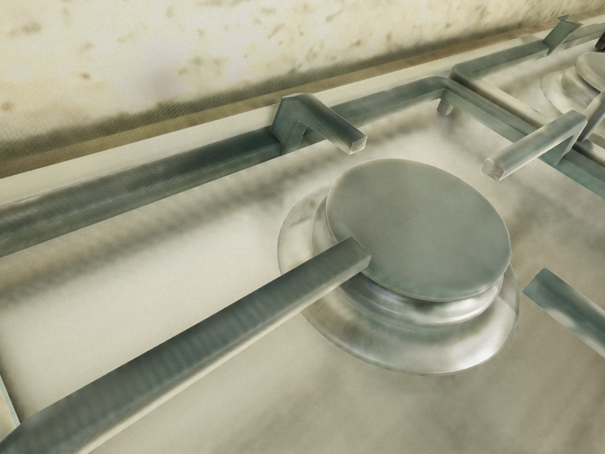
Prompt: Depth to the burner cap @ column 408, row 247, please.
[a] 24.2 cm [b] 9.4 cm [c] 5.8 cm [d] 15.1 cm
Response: d

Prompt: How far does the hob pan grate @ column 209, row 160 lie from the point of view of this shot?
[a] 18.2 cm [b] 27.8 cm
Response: a

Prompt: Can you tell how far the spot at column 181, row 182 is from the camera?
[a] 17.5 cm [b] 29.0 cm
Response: a

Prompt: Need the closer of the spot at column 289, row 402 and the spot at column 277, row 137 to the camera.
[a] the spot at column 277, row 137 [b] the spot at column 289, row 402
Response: b

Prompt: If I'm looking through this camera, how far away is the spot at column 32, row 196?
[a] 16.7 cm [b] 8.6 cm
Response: a

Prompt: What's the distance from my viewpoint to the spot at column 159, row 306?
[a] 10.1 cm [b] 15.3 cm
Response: b

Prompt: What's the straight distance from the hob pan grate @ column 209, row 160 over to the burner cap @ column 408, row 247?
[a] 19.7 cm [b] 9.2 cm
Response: b

